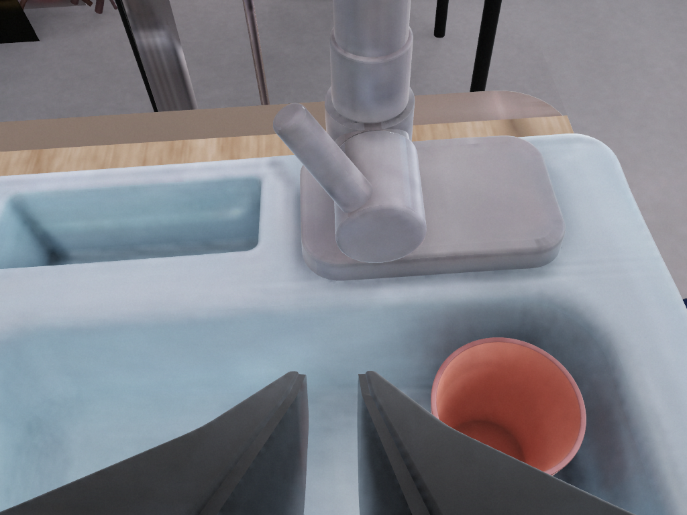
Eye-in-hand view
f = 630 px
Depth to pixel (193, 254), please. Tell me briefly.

Around 262 mm.

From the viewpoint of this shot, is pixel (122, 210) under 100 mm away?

No.

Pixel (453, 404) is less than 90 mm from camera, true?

No.

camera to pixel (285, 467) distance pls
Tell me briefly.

Approximately 65 mm.

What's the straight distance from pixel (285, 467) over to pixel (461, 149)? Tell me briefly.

approx 179 mm

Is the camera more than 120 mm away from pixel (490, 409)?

Yes.

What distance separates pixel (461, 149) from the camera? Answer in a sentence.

I'd say 227 mm.

